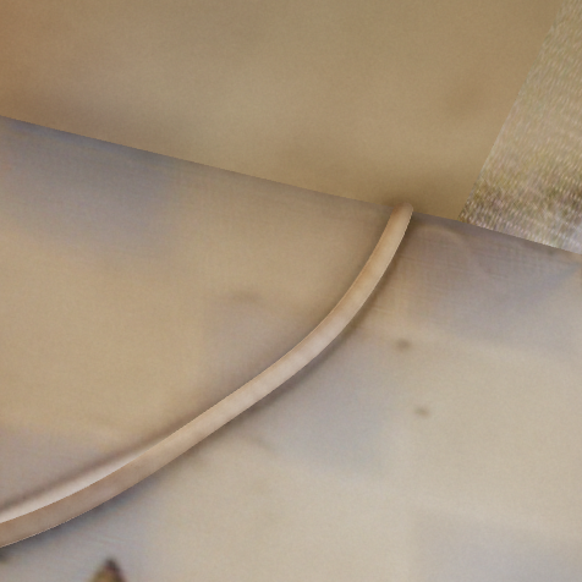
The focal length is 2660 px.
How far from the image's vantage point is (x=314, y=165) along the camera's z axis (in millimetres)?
932

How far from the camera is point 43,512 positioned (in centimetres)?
79.6

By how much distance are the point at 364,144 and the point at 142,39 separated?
0.292ft

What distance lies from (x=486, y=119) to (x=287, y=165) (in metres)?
0.071

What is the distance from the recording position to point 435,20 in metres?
0.886

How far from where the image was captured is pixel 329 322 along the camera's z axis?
2.924 ft

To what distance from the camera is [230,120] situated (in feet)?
3.009

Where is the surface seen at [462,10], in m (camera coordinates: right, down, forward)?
(0.057, -0.093, 0.883)

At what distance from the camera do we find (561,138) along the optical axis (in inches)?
36.35

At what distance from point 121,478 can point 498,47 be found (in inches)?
7.94

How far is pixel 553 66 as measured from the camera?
90.1cm

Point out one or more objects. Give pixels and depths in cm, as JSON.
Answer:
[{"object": "cable", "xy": [377, 259], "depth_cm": 92.0}]

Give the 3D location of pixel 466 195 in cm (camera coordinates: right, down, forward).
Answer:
(6.2, -3.4, 94.4)

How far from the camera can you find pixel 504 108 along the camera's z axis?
0.915 m

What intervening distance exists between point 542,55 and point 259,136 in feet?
0.334
